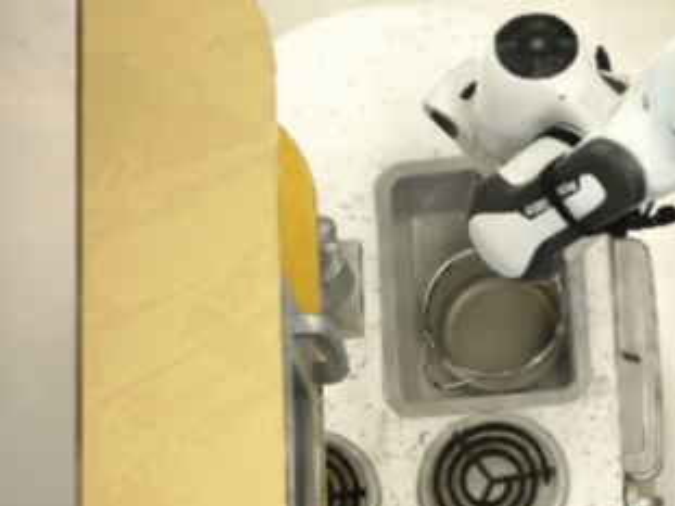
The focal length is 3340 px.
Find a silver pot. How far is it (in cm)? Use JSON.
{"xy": [526, 337], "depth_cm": 307.1}
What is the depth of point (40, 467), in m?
3.601
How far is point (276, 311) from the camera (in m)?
2.561
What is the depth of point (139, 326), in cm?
256.4
